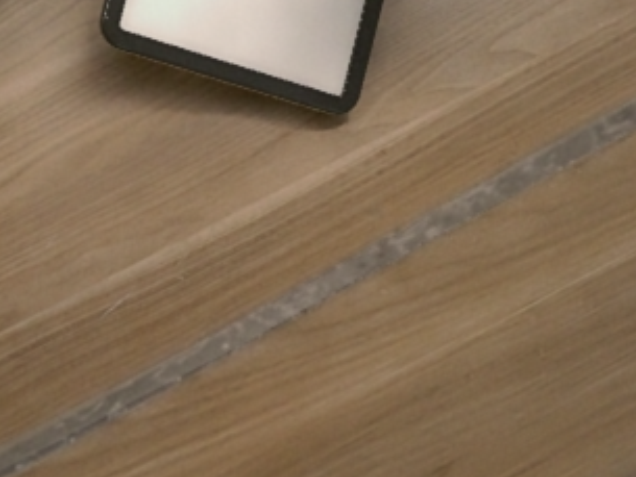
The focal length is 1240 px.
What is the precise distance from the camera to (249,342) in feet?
3.258

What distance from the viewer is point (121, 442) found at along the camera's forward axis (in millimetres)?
980

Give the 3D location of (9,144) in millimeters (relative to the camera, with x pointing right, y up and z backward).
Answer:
(-246, 75, -974)

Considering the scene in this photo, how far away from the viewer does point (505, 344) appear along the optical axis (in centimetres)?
101.7

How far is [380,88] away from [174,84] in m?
0.167

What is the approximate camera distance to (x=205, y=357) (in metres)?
0.989

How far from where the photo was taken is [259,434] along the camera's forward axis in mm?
992

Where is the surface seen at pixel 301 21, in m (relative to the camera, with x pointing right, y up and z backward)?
(-0.013, 0.169, -0.968)

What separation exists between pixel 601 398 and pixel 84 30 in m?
0.510

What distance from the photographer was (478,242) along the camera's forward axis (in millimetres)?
1016

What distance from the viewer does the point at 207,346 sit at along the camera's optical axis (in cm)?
98.9

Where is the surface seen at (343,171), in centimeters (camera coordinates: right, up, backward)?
(2.0, 5.4, -100.4)

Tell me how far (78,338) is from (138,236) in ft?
0.310

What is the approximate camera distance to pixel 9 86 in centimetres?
97.4

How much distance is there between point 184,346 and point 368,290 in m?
0.154

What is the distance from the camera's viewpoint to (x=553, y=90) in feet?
3.365

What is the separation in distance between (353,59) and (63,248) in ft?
0.901

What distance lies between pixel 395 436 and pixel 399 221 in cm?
17.2
